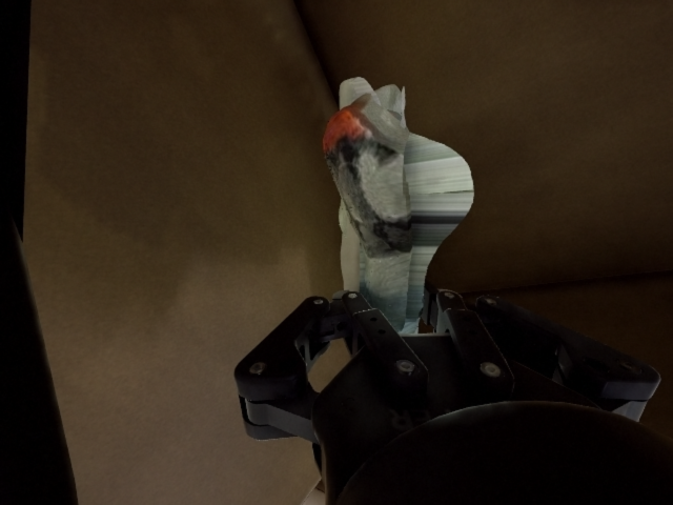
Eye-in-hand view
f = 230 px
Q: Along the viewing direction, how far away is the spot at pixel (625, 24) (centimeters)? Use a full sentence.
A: The range from the camera to the spot at pixel (625, 24) is 16.5 centimeters.
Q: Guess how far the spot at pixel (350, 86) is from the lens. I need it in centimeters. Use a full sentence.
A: The z-distance from the camera to the spot at pixel (350, 86) is 11.1 centimeters.
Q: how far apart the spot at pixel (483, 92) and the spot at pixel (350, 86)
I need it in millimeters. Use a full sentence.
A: The distance separating the spot at pixel (483, 92) and the spot at pixel (350, 86) is roughly 182 millimeters.
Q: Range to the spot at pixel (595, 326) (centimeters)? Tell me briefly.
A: The spot at pixel (595, 326) sits 21.7 centimeters from the camera.
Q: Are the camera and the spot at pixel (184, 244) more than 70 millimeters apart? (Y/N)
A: Y.
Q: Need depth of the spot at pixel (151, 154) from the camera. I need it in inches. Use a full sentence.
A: The spot at pixel (151, 154) appears at a camera distance of 5.2 inches.
